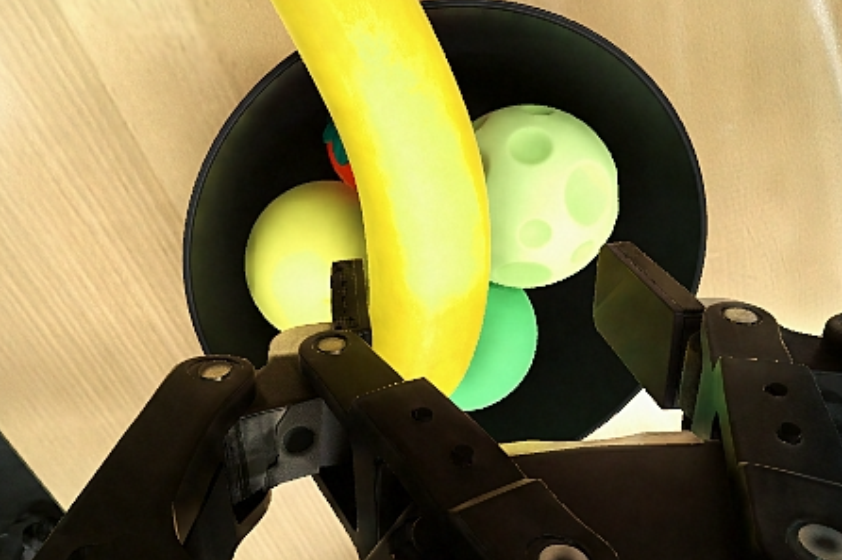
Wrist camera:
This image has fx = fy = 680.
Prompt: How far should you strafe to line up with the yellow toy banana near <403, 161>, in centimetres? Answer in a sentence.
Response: Taken left-right from the claw, the yellow toy banana near <403, 161> is located 1.6 centimetres left.

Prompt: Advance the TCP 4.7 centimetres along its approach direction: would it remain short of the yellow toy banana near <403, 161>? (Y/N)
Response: N.

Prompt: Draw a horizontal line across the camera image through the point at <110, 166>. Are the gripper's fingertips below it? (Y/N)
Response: Y.

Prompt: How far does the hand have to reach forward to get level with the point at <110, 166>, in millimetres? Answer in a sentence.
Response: The fingertips would come level with the point at <110, 166> after a forward move of 116 millimetres.

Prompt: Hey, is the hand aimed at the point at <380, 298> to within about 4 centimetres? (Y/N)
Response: Y.

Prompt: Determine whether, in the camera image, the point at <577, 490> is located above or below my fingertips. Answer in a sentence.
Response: The point at <577, 490> appears below the fingertips in the camera image.

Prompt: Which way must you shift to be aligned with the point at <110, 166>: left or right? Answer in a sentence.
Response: With the gripper as reference, the point at <110, 166> sits to the left.

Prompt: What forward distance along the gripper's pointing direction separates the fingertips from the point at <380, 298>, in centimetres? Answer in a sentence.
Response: The forward distance from the fingertips along the approach axis to the point at <380, 298> is 3.8 centimetres.

